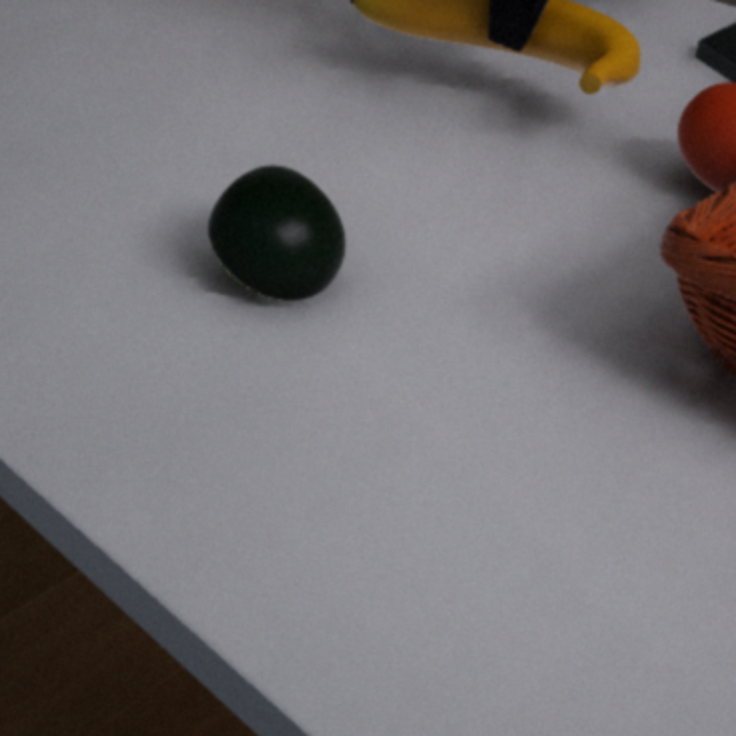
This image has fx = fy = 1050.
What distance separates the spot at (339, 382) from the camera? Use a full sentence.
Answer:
The estimated depth of the spot at (339, 382) from the camera is 415 millimetres.
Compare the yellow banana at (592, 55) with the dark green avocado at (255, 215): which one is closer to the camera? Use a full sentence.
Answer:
Looking at the yellow banana at (592, 55) and the dark green avocado at (255, 215), the camera sits closer to the dark green avocado.
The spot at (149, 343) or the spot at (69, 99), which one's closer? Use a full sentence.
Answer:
When the spot at (69, 99) and the spot at (149, 343) are compared by distance to the camera, the closer is the spot at (149, 343).
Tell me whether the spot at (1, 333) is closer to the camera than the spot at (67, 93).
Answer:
Yes.
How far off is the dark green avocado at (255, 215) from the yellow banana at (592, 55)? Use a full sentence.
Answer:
The vector from the yellow banana at (592, 55) to the dark green avocado at (255, 215) has a length of 253 millimetres.
